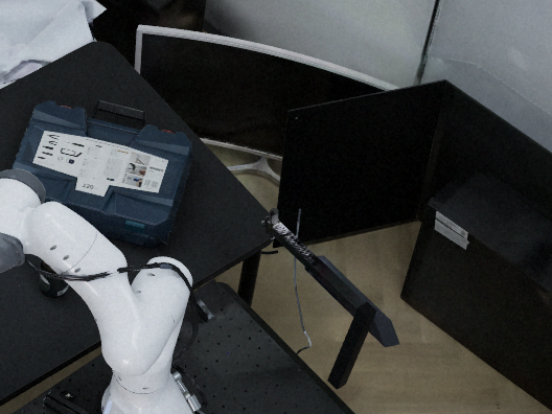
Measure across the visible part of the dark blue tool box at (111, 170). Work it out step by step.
Physical span ≈ 38.0 cm
Endpoints: (18, 147), (183, 189)
Span in pixels = √((183 - 18)² + (189 - 147)²) = 170 px
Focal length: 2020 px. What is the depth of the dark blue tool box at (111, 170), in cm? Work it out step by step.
Depth = focal length × physical span / span in pixels = 2020 × 38.0 / 170 = 451.5 cm
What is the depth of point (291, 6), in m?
5.50
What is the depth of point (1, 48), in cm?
483.2
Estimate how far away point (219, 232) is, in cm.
450.9
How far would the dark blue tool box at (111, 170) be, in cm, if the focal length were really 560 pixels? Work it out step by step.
Depth = focal length × physical span / span in pixels = 560 × 38.0 / 170 = 125.2 cm
